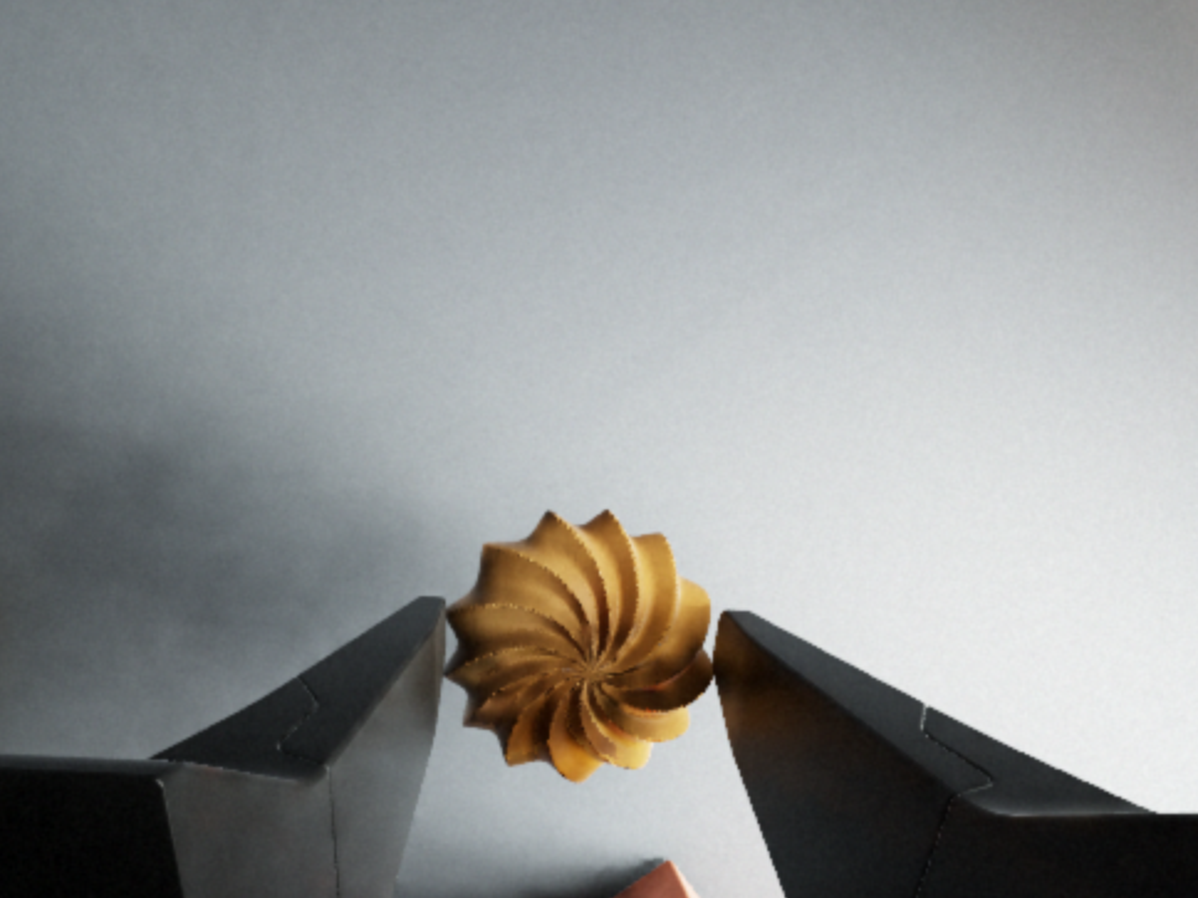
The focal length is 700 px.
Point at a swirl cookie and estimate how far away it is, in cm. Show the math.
Position in the image: (563, 693)
Opposite edges: (577, 524), (577, 784)
Size in pixels = 784 - 524 = 260 px
Real size ≈ 4.1 cm
Distance from the camera = focal length × real size / size in pixels = 700 × 4.1 / 260 = 11.0 cm
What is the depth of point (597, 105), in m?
0.157
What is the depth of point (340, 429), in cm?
16.1
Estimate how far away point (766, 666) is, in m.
0.090
